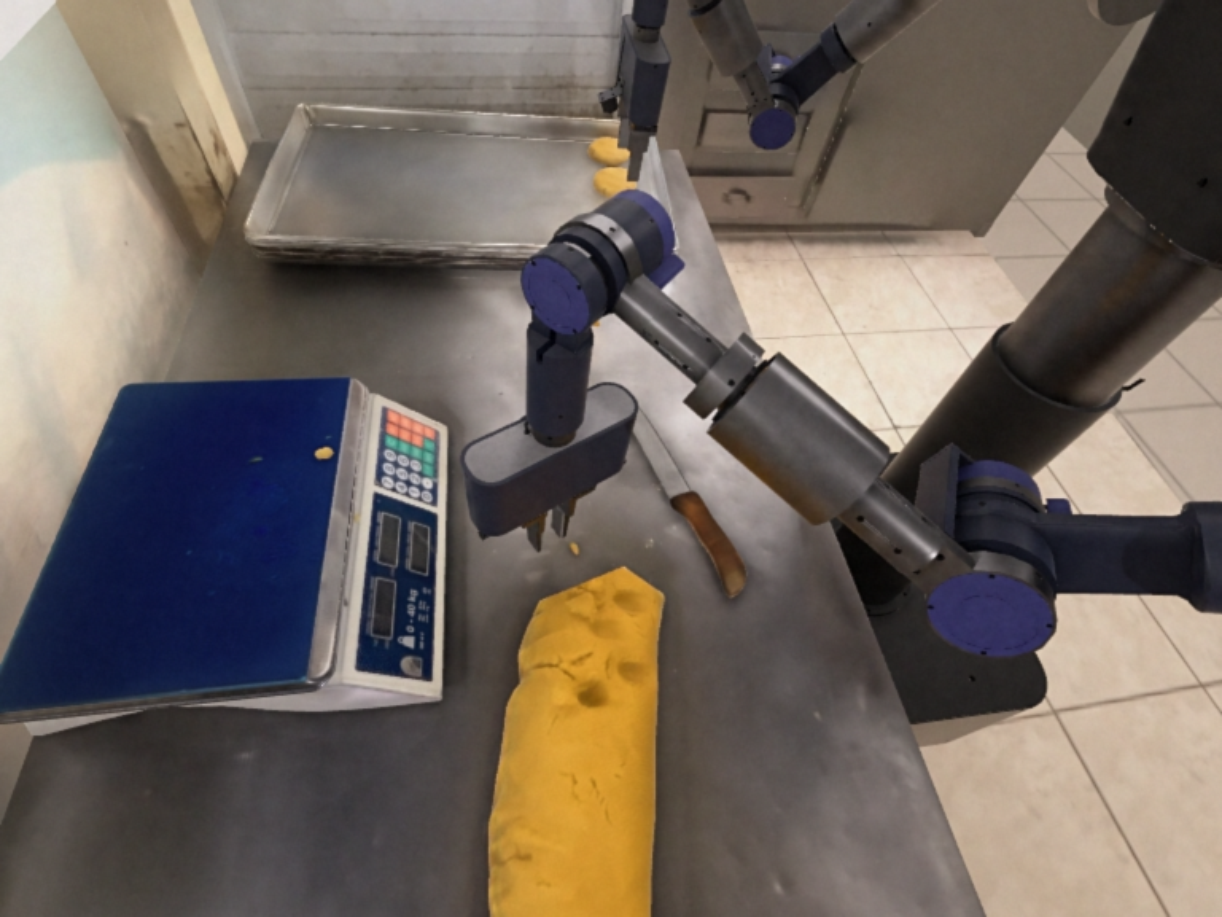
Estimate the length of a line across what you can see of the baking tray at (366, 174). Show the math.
Physical span ≈ 51.9 cm
Edge pixels: (265, 170), (593, 184)
Apparent span = sqrt((593 - 265)^2 + (184 - 170)^2) = 328 px
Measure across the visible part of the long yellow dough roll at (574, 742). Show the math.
Physical span ≈ 13.2 cm
Edge pixels: (502, 739), (655, 746)
Apparent span = sqrt((655 - 502)^2 + (746 - 739)^2) = 153 px
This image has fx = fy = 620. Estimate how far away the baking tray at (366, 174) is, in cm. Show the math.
Depth = focal length * physical span / apparent span = 620 * 51.9 / 328 = 98.1 cm
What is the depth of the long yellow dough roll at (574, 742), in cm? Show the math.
Depth = focal length * physical span / apparent span = 620 * 13.2 / 153 = 53.5 cm
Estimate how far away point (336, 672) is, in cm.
50.8
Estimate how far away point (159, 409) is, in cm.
60.9
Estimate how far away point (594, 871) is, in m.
0.47
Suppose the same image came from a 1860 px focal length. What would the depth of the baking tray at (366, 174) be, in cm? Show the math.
Depth = focal length * physical span / apparent span = 1860 * 51.9 / 328 = 294.3 cm
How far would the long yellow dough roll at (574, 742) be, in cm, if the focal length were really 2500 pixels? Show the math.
Depth = focal length * physical span / apparent span = 2500 * 13.2 / 153 = 215.7 cm
